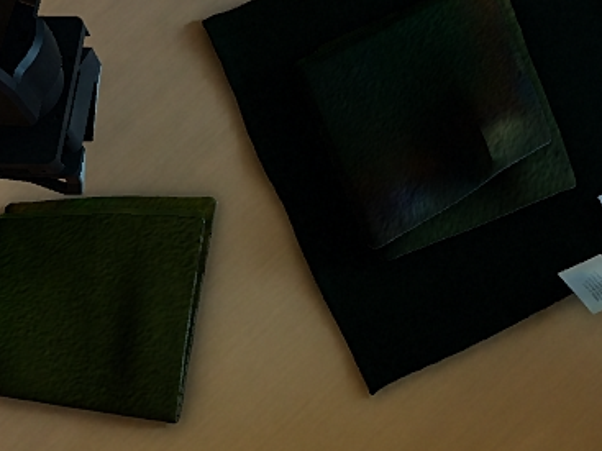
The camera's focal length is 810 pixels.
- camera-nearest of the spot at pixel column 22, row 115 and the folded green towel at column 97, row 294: the spot at pixel column 22, row 115
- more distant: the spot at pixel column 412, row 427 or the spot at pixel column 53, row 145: the spot at pixel column 412, row 427
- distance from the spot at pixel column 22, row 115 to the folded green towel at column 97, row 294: 0.191 meters
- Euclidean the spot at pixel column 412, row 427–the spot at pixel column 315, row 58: 0.280 meters
